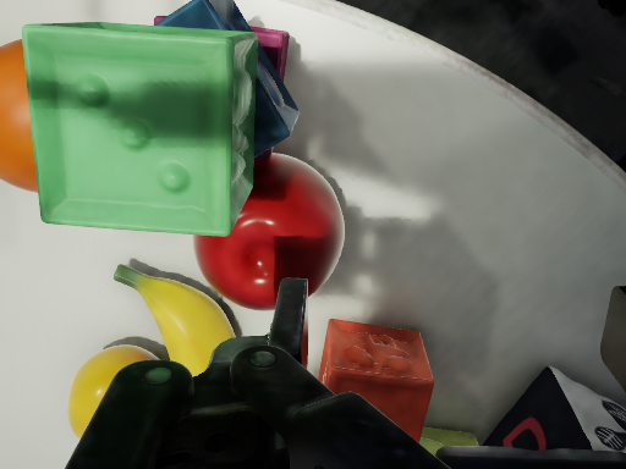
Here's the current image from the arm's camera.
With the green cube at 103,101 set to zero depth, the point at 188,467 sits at -5 centimetres.
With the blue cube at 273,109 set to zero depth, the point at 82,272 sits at 14 centimetres.
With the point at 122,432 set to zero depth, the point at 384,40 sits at 21 centimetres.
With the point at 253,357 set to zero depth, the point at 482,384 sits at 25 centimetres.
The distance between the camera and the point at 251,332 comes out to 36 centimetres.
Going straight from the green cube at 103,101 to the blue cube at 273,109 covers 6 centimetres.
